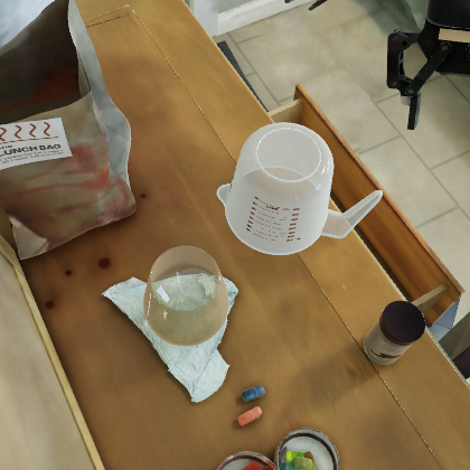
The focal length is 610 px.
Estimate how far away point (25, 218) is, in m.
0.665
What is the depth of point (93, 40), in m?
0.924
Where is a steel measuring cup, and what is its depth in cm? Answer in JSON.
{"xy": [323, 459], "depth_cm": 62.3}
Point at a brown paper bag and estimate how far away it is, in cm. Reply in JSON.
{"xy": [64, 120], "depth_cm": 53.0}
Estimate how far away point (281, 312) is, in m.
0.708
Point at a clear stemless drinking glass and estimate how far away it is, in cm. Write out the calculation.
Pixel: (185, 282)
Edges: (186, 246), (186, 345)
Size in pixels = 345 − 246 = 99 px
Physical size ≈ 10.4 cm
Depth = focal length × physical size ÷ size in pixels = 610 × 10.4 ÷ 99 = 64.1 cm
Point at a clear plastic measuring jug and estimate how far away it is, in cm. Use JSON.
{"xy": [265, 191], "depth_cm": 66.0}
